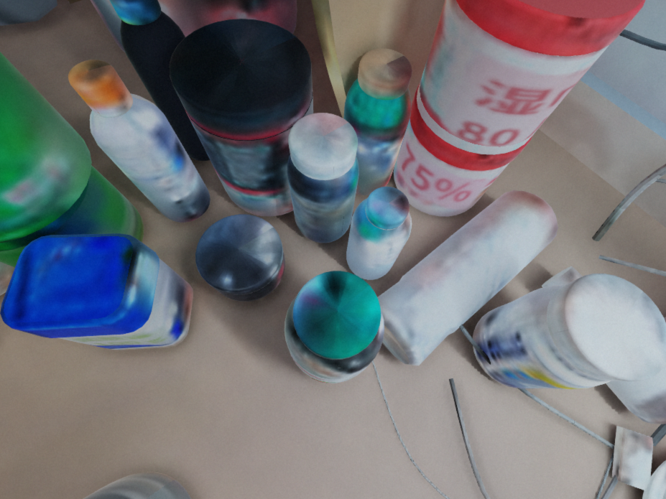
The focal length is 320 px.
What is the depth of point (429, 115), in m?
0.223
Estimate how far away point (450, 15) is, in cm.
17.5
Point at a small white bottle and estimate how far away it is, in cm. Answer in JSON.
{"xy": [131, 145], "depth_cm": 19.6}
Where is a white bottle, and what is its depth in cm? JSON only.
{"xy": [506, 336], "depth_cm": 20.7}
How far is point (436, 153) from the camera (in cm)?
23.7
